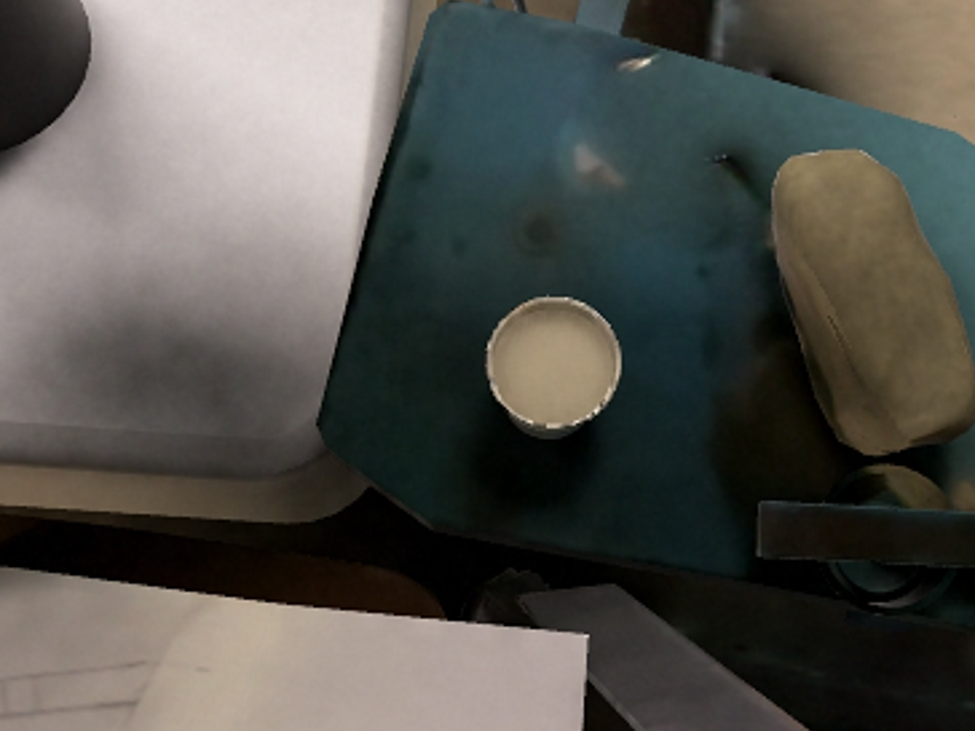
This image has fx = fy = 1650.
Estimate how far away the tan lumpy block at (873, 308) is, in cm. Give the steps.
Real size ≈ 15.1 cm
Endpoints: (824, 150), (916, 446)
Apparent size = √((916 − 824)² + (446 − 150)²) = 310 px
Depth = focal length × real size ÷ apparent size = 1650 × 15.1 ÷ 310 = 80.4 cm
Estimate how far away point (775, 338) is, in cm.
85.1
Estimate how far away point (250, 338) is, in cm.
90.0
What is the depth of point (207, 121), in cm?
93.4
